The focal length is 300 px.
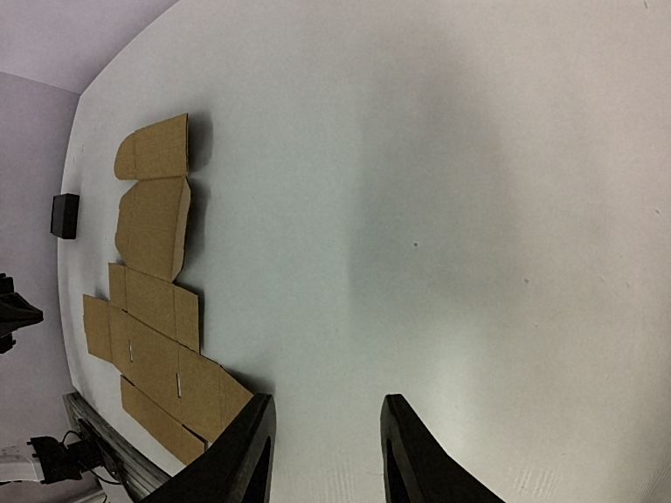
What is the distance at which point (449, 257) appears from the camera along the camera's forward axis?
157 mm

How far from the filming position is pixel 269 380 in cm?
20.6

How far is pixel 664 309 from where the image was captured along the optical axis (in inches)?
3.80

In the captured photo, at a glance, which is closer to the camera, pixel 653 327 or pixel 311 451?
pixel 653 327

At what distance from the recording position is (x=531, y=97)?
134 millimetres

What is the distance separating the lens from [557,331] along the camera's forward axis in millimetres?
129

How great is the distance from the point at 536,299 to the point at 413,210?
0.088 metres

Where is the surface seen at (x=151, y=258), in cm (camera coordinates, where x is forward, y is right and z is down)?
(26.1, -18.7, 0.7)

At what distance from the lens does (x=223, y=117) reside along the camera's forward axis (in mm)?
229

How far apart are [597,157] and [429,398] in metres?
0.177

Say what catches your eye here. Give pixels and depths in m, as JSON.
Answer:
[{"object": "black rectangular box", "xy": [58, 226], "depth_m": 0.382}, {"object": "brown unfolded cardboard box", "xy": [149, 217], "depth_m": 0.266}]

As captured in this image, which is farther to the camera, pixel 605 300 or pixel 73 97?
pixel 73 97

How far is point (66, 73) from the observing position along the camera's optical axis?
1.260 ft

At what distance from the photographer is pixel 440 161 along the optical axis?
158 millimetres

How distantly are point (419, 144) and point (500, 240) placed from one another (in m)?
0.073

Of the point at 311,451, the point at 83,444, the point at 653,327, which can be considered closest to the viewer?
the point at 653,327

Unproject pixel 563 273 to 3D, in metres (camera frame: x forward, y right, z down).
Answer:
(0.129, 0.125, 0.012)

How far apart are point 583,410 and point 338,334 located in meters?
0.170
